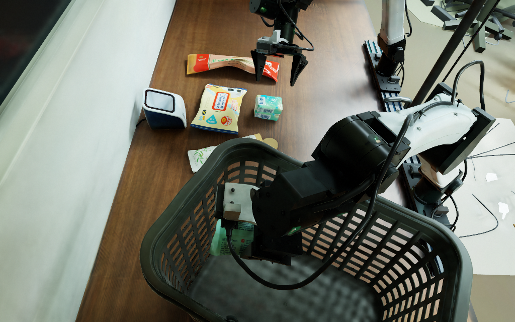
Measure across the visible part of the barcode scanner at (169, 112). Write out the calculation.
True span ≈ 12.4 cm
Endpoints: (142, 107), (186, 116)
Span in pixels = sqrt((186 - 142)^2 + (116 - 107)^2) = 45 px
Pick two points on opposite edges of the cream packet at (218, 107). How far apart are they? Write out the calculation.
True span ≈ 11.7 cm
Endpoints: (200, 104), (239, 112)
Span in pixels = sqrt((239 - 200)^2 + (112 - 104)^2) = 40 px
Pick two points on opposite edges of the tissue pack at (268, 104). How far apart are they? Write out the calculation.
True span ≈ 7.7 cm
Endpoints: (255, 103), (282, 105)
Span in pixels = sqrt((282 - 255)^2 + (105 - 103)^2) = 27 px
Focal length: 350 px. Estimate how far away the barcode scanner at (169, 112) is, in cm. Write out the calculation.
Distance = focal length * true span / span in pixels = 350 * 12.4 / 45 = 96.4 cm
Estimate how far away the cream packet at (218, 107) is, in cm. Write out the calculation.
Distance = focal length * true span / span in pixels = 350 * 11.7 / 40 = 102.4 cm
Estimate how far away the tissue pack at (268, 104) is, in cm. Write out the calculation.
Distance = focal length * true span / span in pixels = 350 * 7.7 / 27 = 99.8 cm
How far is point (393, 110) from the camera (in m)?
1.099
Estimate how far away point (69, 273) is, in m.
0.633
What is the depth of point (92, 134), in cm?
69.6
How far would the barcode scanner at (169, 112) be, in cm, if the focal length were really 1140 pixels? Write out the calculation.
Distance = focal length * true span / span in pixels = 1140 * 12.4 / 45 = 314.1 cm
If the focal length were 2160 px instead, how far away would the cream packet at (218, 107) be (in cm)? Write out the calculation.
Distance = focal length * true span / span in pixels = 2160 * 11.7 / 40 = 631.8 cm
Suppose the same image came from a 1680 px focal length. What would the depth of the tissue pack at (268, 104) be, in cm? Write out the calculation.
Distance = focal length * true span / span in pixels = 1680 * 7.7 / 27 = 479.1 cm
